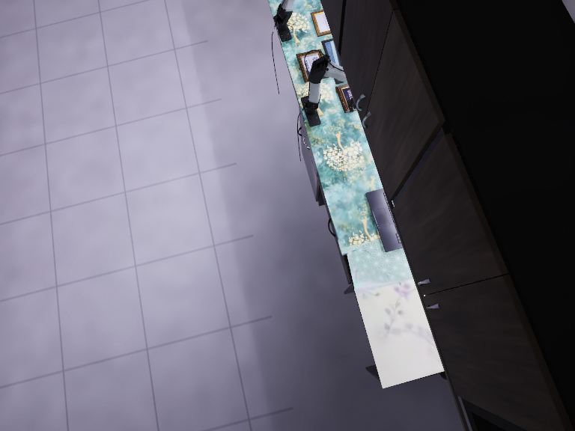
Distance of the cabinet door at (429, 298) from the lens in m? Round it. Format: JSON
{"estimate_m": 1.3}
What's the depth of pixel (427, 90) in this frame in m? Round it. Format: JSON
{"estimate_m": 0.9}
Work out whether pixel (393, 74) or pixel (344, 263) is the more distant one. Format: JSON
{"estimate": "pixel (344, 263)"}
